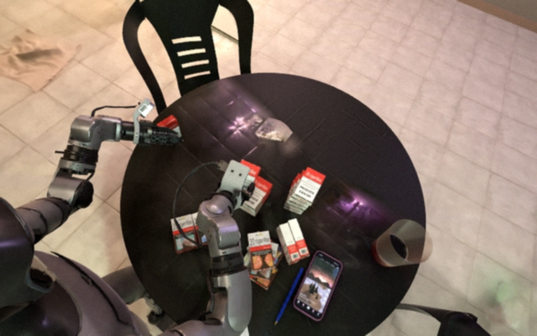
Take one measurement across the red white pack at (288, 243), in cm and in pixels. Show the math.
Actual size ≈ 9.6 cm
Edges: (281, 224), (295, 263)
Size in pixels = √((295 - 281)² + (263 - 224)²) = 41 px
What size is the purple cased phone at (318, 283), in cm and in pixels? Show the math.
Actual size ≈ 15.9 cm
Edges: (305, 314), (331, 256)
Size in pixels = √((331 - 305)² + (314 - 256)²) = 64 px
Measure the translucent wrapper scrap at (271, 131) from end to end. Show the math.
Actual size ≈ 9.6 cm
Edges: (263, 123), (283, 141)
Size in pixels = √((283 - 263)² + (141 - 123)²) = 27 px
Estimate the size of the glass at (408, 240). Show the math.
Actual size ≈ 15.4 cm
Edges: (371, 246), (431, 238)
Size in pixels = √((431 - 371)² + (246 - 238)²) = 61 px
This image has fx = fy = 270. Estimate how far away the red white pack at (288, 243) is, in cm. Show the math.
Distance = focal length · actual size / size in pixels = 270 · 9.6 / 41 = 63.2 cm
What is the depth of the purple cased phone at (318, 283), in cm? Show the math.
Distance = focal length · actual size / size in pixels = 270 · 15.9 / 64 = 67.1 cm
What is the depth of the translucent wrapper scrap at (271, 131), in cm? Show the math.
Distance = focal length · actual size / size in pixels = 270 · 9.6 / 27 = 96.0 cm
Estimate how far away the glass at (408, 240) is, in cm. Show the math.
Distance = focal length · actual size / size in pixels = 270 · 15.4 / 61 = 68.2 cm
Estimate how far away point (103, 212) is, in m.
1.516
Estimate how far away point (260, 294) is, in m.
0.699
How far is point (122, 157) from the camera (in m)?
1.696
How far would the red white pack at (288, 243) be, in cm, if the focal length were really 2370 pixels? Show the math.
Distance = focal length · actual size / size in pixels = 2370 · 9.6 / 41 = 554.9 cm
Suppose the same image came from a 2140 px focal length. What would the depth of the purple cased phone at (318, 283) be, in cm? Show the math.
Distance = focal length · actual size / size in pixels = 2140 · 15.9 / 64 = 531.7 cm
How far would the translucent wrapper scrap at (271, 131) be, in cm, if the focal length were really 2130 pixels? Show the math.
Distance = focal length · actual size / size in pixels = 2130 · 9.6 / 27 = 757.3 cm
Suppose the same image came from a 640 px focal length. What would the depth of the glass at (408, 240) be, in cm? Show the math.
Distance = focal length · actual size / size in pixels = 640 · 15.4 / 61 = 161.6 cm
